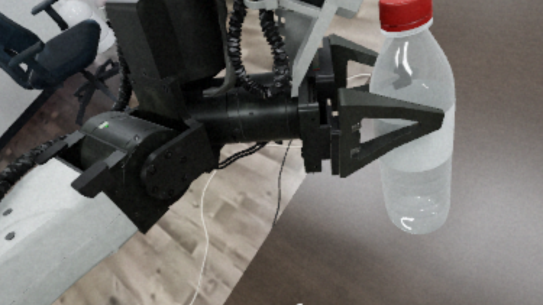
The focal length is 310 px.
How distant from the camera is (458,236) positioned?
440 millimetres

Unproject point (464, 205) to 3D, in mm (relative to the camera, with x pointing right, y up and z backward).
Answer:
(284, -80, -457)

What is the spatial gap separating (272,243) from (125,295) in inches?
52.16

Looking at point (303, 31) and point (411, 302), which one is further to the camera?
point (411, 302)

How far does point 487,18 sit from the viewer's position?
0.602m

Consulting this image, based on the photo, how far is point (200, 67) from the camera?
22.2cm

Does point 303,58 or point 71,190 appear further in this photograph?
point 303,58

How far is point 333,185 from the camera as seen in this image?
21.83 inches

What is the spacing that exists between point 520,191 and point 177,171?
47.6 cm

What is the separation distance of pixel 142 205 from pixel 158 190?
15 millimetres

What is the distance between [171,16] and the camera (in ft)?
0.661

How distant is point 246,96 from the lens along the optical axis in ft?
0.782

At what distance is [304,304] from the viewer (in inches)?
18.70

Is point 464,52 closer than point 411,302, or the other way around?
point 411,302

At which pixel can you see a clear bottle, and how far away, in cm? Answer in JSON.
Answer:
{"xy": [416, 72], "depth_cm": 21.2}

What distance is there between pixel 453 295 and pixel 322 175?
0.877 ft

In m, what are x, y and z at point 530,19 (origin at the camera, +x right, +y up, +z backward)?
(0.465, 0.238, -0.565)

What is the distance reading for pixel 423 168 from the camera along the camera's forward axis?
255 millimetres
